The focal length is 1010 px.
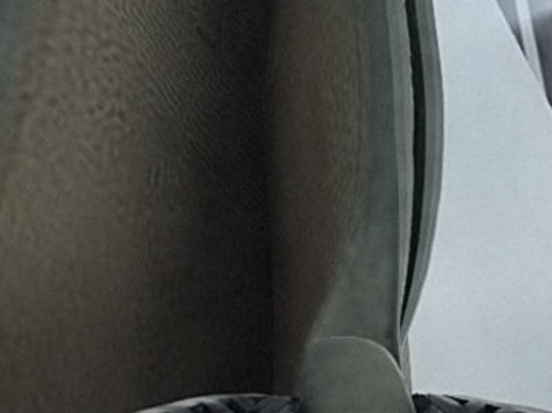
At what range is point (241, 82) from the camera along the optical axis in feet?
0.68

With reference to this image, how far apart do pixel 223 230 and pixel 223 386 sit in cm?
2.9

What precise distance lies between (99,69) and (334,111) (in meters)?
0.04

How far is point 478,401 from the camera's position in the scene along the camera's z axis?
0.08 meters

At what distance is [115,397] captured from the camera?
0.484 feet

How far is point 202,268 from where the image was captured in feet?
0.59

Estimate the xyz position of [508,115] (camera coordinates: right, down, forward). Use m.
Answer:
(0.130, -0.051, 0.556)

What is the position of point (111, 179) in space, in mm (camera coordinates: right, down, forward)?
(-25, -4, 157)

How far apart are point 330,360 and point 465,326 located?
296mm

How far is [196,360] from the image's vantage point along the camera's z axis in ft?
0.56

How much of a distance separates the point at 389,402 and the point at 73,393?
0.07 metres

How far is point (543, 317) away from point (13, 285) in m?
0.42

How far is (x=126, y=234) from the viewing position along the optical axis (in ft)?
0.52

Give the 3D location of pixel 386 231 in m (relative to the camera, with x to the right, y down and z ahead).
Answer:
(0.011, 0.003, 0.103)

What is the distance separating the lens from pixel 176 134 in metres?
0.18

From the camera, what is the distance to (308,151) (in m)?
0.16

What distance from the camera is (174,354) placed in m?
0.17

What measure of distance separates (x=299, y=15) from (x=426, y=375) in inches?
6.57
